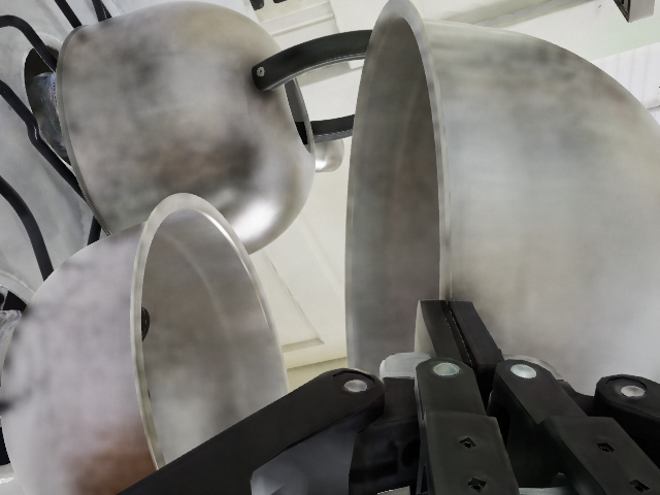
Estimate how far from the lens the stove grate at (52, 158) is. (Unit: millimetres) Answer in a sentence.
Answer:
From the lens, the stove grate at (52, 158) is about 375 millimetres away.
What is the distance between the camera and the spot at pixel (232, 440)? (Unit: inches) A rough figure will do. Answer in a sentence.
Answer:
In this image, the depth of the spot at pixel (232, 440) is roughly 4 inches.
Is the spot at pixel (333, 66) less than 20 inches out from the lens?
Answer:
No.
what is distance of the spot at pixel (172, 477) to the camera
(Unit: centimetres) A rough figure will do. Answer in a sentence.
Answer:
The distance between the lens and the spot at pixel (172, 477) is 9 centimetres.
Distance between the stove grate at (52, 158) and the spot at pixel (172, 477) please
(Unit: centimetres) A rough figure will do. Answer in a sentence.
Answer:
The 3D distance between the stove grate at (52, 158) and the spot at pixel (172, 477) comes to 33 centimetres.
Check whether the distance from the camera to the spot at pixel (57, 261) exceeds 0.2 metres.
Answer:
Yes.
